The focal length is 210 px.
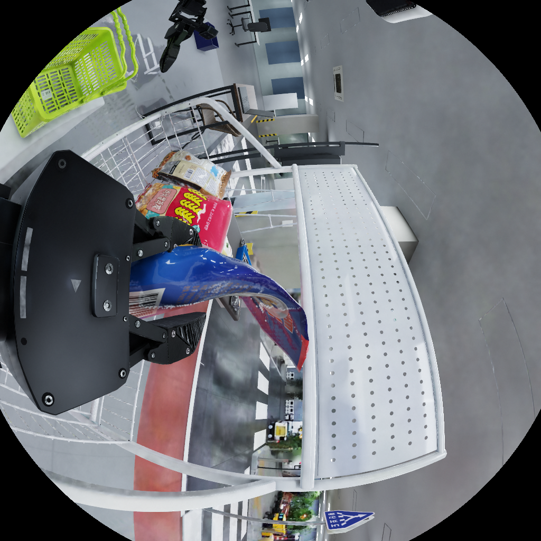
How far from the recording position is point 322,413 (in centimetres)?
20.3

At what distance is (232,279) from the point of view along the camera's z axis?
14.0 cm

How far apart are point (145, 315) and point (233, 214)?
5.511ft

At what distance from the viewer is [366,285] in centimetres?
30.2

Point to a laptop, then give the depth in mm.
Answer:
[246,104], 1442 mm

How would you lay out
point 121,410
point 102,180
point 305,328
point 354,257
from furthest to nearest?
point 121,410, point 354,257, point 305,328, point 102,180

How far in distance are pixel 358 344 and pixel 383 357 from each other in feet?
0.131

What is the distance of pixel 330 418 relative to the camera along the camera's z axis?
198 mm

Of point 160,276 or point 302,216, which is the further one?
point 302,216

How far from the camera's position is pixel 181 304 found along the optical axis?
0.158 metres

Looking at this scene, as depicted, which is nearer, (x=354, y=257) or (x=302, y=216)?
(x=354, y=257)

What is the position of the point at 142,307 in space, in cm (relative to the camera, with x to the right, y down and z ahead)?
(-9.6, 2.8, 13.7)

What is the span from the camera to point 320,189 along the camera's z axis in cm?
47.2

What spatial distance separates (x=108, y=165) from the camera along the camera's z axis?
1.039m

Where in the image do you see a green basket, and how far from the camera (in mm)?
[120,86], 331 mm

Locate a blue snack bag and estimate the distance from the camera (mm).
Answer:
[189, 283], 132 mm

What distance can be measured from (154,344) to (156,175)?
0.460 metres

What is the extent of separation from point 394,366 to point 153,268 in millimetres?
289

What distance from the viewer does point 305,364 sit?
23.1cm

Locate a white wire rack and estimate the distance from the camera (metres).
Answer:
(318, 337), 0.263 metres

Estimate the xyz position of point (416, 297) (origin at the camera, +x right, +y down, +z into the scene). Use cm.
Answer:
(22.9, 4.2, 27.1)
